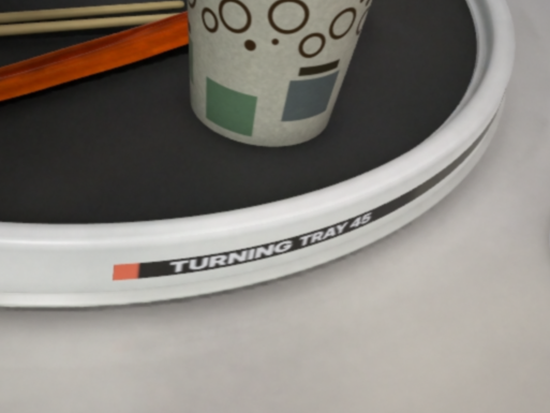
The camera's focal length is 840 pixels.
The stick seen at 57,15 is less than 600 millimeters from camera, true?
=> yes
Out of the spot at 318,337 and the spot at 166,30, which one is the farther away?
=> Checking the spot at 318,337 against the spot at 166,30, the farther from the camera turns out to be the spot at 166,30.
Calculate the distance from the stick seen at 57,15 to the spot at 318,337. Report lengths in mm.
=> The stick seen at 57,15 and the spot at 318,337 are 201 millimeters apart.
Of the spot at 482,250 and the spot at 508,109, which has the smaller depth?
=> Of the two, the spot at 482,250 and the spot at 508,109, the one nearest the camera is the spot at 482,250.
